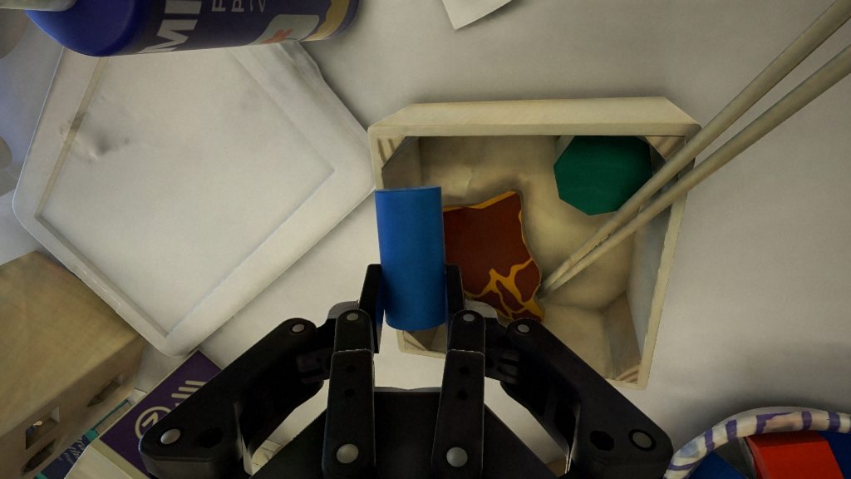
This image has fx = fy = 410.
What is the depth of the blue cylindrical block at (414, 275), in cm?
17.7
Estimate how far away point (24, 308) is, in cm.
37.6
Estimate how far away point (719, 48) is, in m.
0.186
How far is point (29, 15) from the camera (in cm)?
11.8
